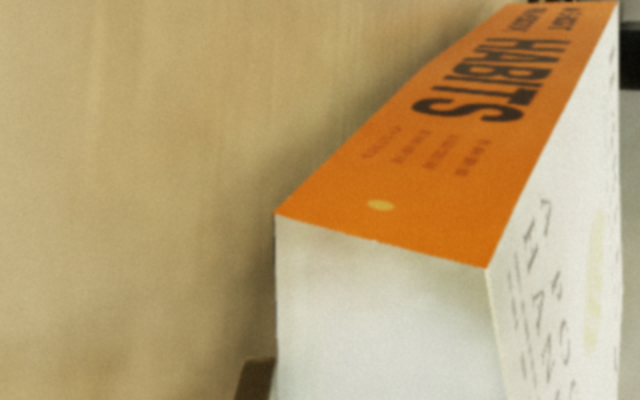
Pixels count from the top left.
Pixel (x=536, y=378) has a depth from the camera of 5.7 inches.
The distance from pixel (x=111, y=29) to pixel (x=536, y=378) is 4.2 inches.
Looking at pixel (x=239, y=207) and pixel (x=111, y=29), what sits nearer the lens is pixel (x=111, y=29).
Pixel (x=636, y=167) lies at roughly 23.4 inches from the camera.
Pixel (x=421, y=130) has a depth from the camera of 6.6 inches.
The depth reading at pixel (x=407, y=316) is 5.0 inches.
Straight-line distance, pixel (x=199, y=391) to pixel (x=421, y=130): 3.1 inches.
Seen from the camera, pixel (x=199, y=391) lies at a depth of 6.1 inches.
